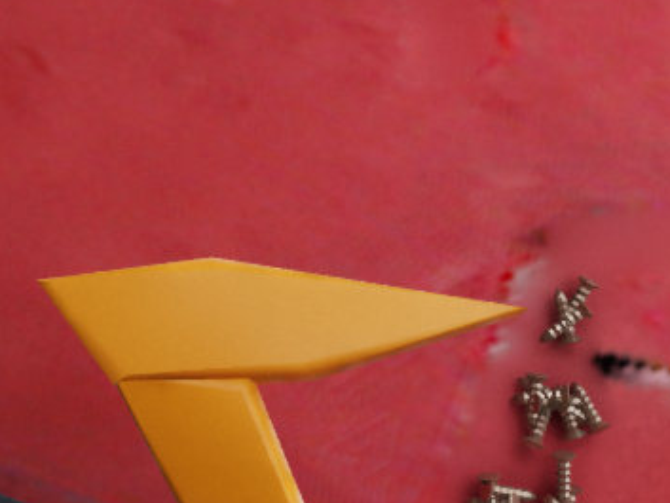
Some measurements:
### i need the depth for the surface at [133, 300]
[A] 11.9 centimeters
[B] 24.0 centimeters
A

### What distance separates the surface at [118, 306] from the camera?
[A] 5.6 centimeters
[B] 11.9 centimeters
[C] 3.8 centimeters
[D] 8.1 centimeters
B

### please estimate depth for the surface at [260, 348]
[A] 5.5 centimeters
[B] 11.7 centimeters
[C] 8.1 centimeters
B

### How far away from the viewer does the surface at [194, 350] sit?
[A] 5.6 centimeters
[B] 24.3 centimeters
[C] 11.7 centimeters
C

### what is distance between the surface at [133, 300] and the surface at [194, 350]
[A] 2.6 centimeters
[B] 5.4 centimeters
[C] 1.3 centimeters
C

### Depth reading at the surface at [86, 291]?
[A] 11.9 centimeters
[B] 7.5 centimeters
A

